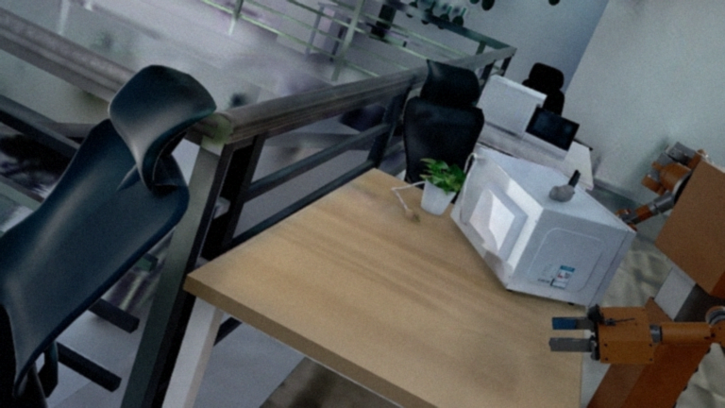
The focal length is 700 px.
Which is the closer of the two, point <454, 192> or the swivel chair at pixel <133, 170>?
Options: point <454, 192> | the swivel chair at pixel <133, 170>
the swivel chair at pixel <133, 170>

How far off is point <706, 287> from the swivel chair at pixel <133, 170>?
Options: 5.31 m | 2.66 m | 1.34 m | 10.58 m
1.34 m

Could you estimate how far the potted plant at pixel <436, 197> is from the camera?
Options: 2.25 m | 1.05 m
2.25 m

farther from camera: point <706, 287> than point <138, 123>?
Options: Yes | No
Yes

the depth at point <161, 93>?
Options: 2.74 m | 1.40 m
1.40 m

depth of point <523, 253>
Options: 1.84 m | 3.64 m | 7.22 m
1.84 m

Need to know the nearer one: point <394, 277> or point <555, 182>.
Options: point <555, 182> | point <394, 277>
point <394, 277>

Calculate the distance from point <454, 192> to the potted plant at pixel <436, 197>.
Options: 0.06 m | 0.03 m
0.06 m

